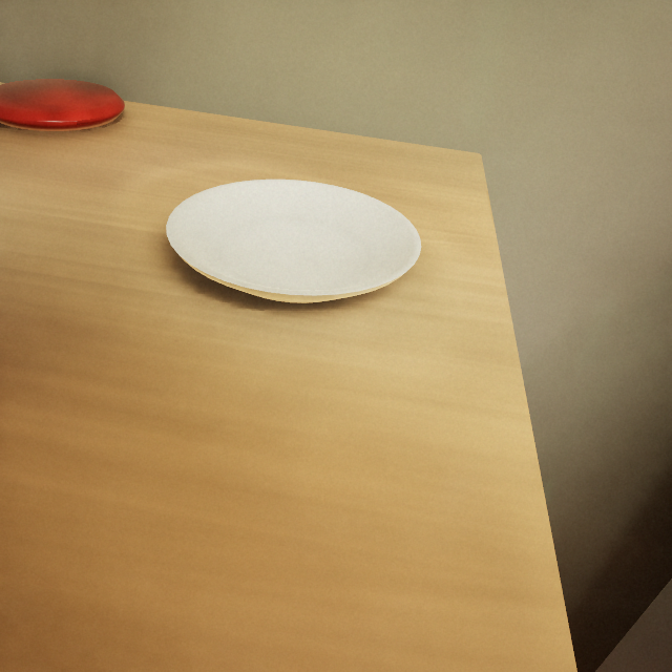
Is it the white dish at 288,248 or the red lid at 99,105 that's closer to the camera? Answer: white dish
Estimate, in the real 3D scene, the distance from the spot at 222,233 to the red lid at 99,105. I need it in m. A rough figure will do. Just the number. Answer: 0.16
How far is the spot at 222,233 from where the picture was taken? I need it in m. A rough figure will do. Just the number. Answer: 0.23
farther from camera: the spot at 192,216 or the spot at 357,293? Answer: spot at 192,216
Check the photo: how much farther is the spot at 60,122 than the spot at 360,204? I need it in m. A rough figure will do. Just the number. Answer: 0.06
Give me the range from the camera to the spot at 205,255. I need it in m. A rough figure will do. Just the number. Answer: 0.20
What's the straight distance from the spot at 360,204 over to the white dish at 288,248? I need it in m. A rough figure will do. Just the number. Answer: 0.04
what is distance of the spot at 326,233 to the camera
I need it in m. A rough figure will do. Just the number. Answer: 0.24
